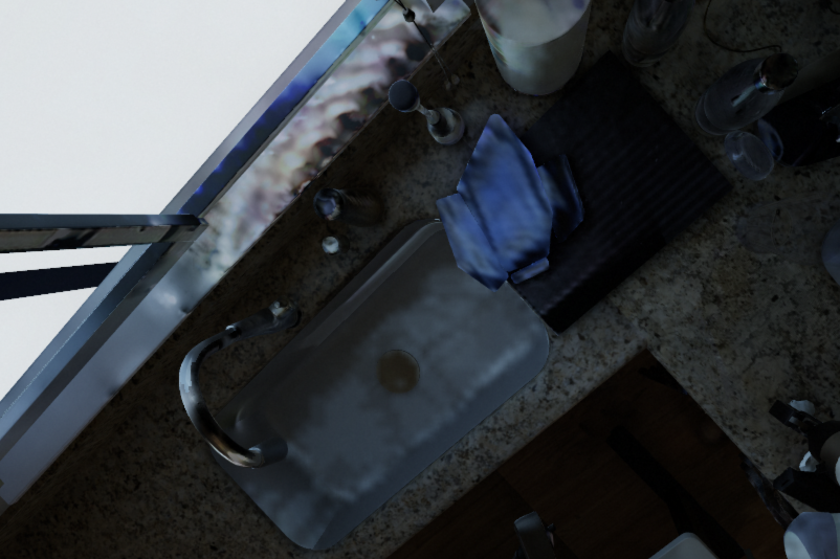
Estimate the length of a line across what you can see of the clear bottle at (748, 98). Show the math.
Physical size ≈ 8.0 cm
Edge pixels: (727, 70), (762, 116)
Size in pixels = √((762 - 727)² + (116 - 70)²) = 58 px
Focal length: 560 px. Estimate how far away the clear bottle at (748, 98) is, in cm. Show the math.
Depth = focal length · physical size / size in pixels = 560 · 8.0 / 58 = 77.2 cm
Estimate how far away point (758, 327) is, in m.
1.003
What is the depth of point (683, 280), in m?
1.009
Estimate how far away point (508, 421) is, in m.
1.107
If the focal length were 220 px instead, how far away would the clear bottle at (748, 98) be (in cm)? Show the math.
Depth = focal length · physical size / size in pixels = 220 · 8.0 / 58 = 30.3 cm
